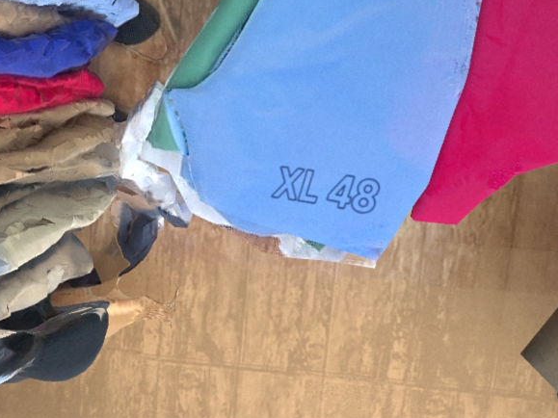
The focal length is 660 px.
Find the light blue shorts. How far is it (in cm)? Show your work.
Position in the image: (299, 106)
Opposite edges: (243, 27), (456, 104)
Size in pixels = √((456 - 243)² + (104 - 27)²) = 226 px
Actual size ≈ 28.2 cm
Depth = focal length · actual size / size in pixels = 660 · 28.2 / 226 = 82.4 cm
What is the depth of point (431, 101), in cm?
82.1
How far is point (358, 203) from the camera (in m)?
0.848
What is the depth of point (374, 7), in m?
0.808
